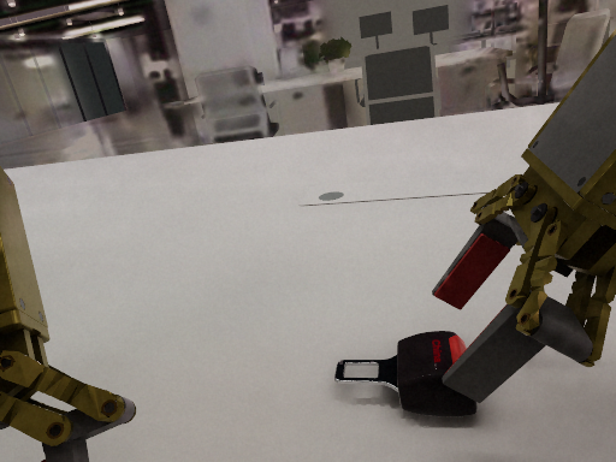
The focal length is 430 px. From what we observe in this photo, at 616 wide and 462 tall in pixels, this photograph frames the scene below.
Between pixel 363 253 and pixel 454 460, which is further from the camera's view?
pixel 363 253

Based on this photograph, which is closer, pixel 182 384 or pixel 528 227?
pixel 528 227

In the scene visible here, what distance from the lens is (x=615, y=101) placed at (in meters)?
0.192

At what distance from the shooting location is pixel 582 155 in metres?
0.195

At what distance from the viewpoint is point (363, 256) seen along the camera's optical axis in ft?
1.565

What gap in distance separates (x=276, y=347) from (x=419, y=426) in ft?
0.438

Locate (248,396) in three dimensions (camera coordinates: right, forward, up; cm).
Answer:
(-4.2, 30.6, -11.7)

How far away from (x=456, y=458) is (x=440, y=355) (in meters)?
0.058

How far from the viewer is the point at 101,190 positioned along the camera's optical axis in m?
0.981

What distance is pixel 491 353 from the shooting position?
213 millimetres

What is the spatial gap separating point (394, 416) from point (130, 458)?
6.60 inches

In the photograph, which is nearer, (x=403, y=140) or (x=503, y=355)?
(x=503, y=355)

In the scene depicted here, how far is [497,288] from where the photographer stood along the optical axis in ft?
1.251

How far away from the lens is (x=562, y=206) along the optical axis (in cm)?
20.6

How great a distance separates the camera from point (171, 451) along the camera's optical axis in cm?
27.2

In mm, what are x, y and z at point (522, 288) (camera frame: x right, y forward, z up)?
(97, 195, -26)

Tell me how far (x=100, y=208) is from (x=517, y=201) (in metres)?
0.791
